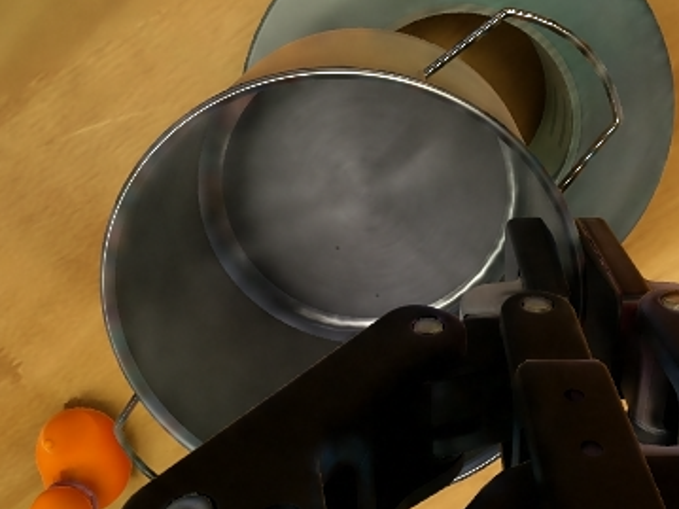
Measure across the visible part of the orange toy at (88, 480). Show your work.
True size ≈ 3.5 cm
Edges: (40, 474), (126, 485)
Apparent size = √((126 - 40)² + (485 - 474)²) = 87 px
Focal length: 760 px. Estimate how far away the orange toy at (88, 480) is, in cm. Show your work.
Distance = focal length · true size / apparent size = 760 · 3.5 / 87 = 30.6 cm
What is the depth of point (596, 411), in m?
0.090
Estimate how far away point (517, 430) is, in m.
0.101
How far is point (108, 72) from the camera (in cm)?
28.4
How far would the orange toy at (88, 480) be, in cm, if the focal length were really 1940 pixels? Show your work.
Distance = focal length · true size / apparent size = 1940 · 3.5 / 87 = 78.0 cm
